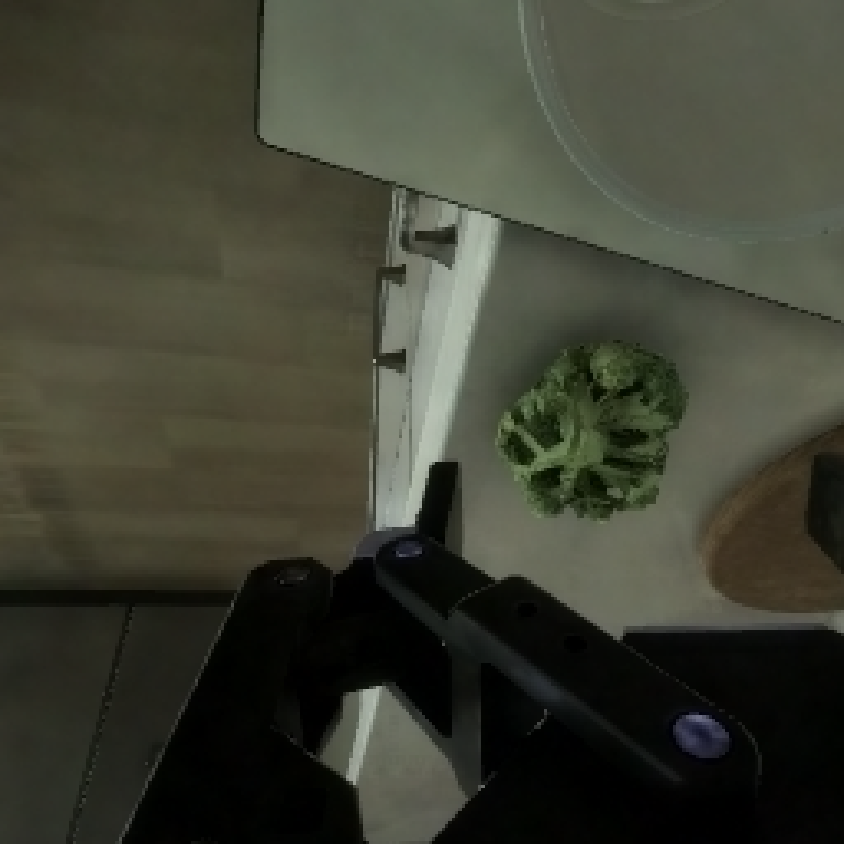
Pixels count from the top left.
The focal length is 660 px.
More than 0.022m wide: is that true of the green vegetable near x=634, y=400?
Yes
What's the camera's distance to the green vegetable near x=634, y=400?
0.193m
